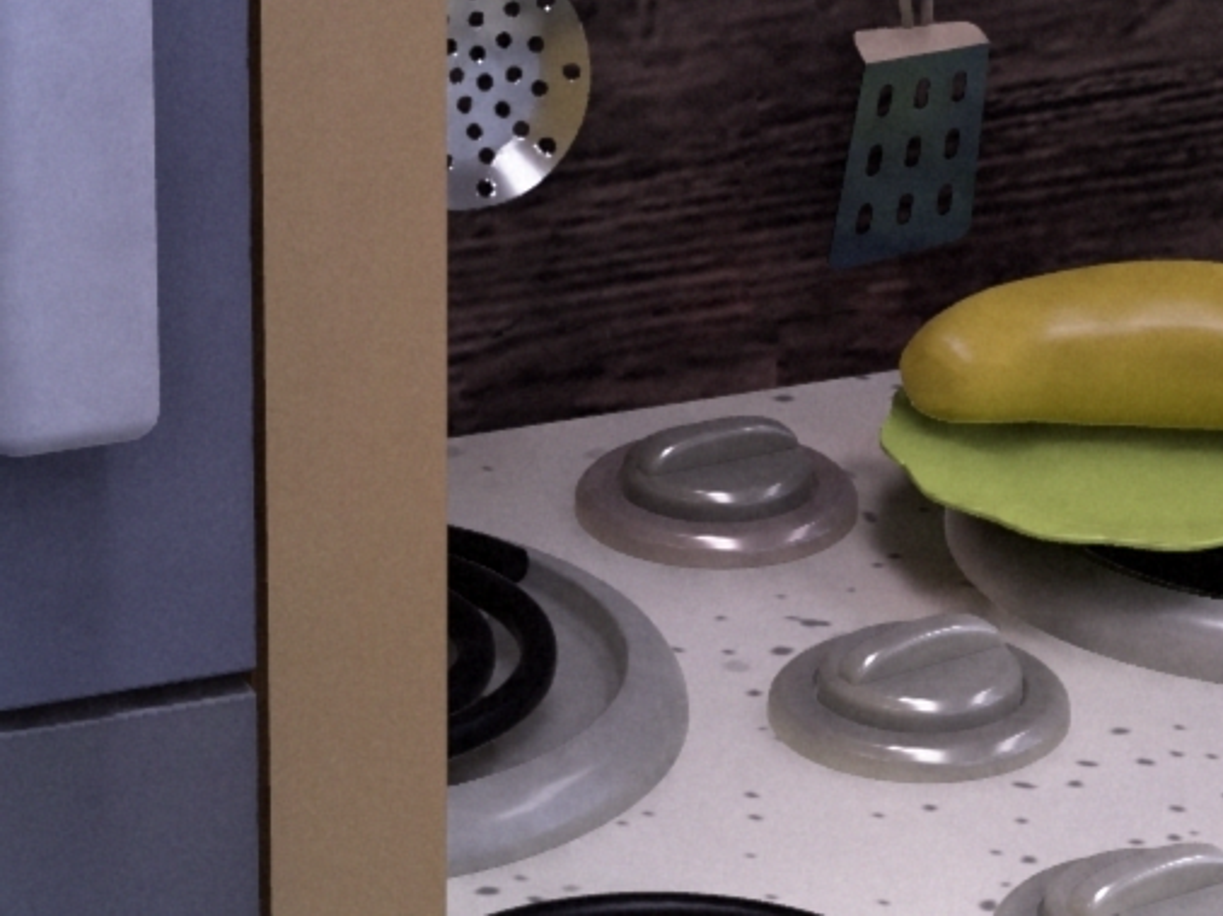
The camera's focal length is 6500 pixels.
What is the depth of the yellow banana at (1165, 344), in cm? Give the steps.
Physical size ≈ 3.2 cm
Edge pixels: (1162, 427), (1169, 261)
Size in the image = √((1169 − 1162)² + (427 − 261)²) = 166 px
Distance = focal length × physical size / size in the image = 6500 × 3.2 / 166 = 125.3 cm
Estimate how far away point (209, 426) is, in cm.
82.6
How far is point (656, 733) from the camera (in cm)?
115.5
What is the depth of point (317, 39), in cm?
81.1
